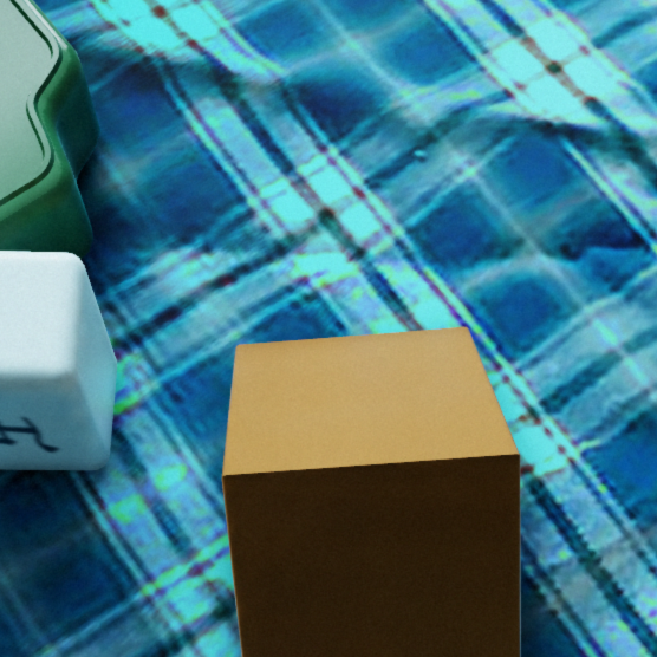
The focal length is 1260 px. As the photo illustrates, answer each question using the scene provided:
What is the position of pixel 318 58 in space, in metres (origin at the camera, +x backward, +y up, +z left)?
(-0.176, 0.036, 0.001)

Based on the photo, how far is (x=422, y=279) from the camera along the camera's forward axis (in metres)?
0.160

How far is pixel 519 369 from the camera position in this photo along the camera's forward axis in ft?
0.505

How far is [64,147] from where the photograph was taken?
16.1cm

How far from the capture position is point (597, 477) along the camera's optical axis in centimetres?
14.8

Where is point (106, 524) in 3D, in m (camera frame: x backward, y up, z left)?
(-0.145, -0.023, 0.026)

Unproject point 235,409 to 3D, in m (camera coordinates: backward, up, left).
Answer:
(-0.136, -0.009, 0.010)

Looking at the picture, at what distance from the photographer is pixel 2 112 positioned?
15.4cm

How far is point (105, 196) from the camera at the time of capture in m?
0.167

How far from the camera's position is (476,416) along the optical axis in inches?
5.10

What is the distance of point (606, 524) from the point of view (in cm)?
14.6

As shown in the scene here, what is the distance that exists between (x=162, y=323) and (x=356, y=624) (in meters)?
0.050

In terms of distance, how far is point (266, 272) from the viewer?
0.161 meters
